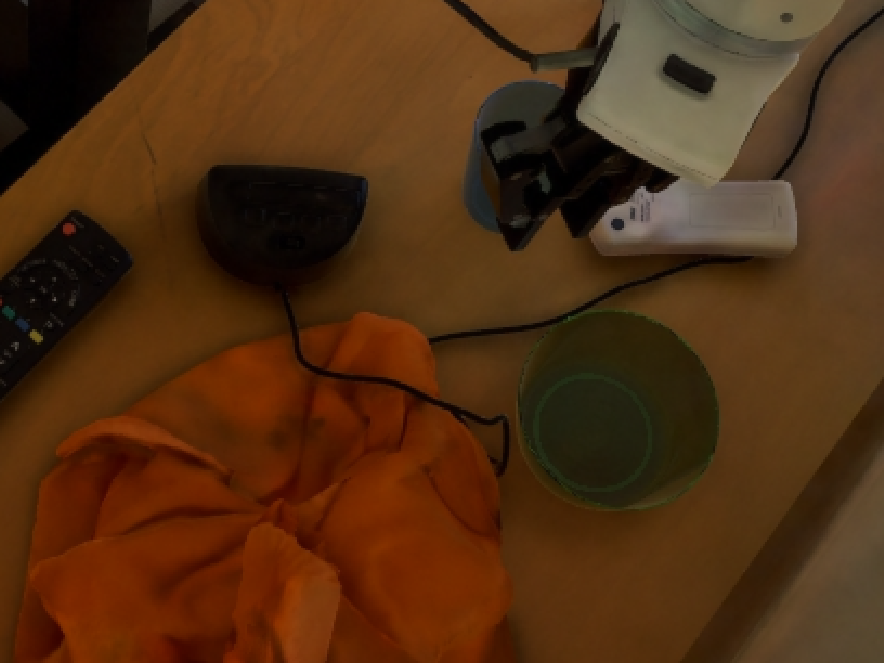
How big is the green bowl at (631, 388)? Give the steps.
Physical span ≈ 11.8 cm
Opposite edges: (516, 410), (719, 410)
Span in pixels = 719 − 516 = 203 px
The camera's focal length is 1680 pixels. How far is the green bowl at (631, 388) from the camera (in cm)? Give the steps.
Depth = focal length × physical span ÷ span in pixels = 1680 × 11.8 ÷ 203 = 97.7 cm
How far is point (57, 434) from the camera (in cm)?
96.5
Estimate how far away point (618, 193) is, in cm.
84.4
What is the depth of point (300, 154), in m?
1.053
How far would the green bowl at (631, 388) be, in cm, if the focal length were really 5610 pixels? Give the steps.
Depth = focal length × physical span ÷ span in pixels = 5610 × 11.8 ÷ 203 = 326.1 cm
